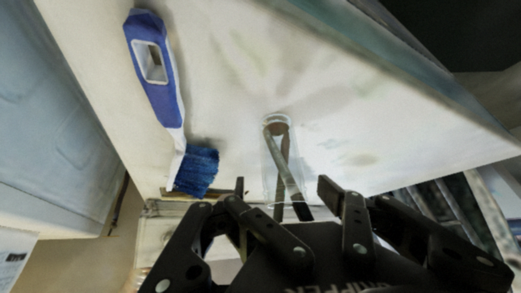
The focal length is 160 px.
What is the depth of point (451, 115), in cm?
21.7
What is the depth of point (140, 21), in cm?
9.6
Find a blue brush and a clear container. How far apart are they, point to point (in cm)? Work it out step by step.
Blue brush: at (161, 94), depth ≈ 13.5 cm
Clear container: at (277, 127), depth ≈ 18.3 cm
Gap across the image ≈ 10.2 cm
Depth gap = 18.3 - 13.5 = 4.8 cm
Total distance = sqrt(gap across the image^2 + depth gap^2) = sqrt(10.2^2 + 4.8^2) = 11.3 cm
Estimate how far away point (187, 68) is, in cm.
13.8
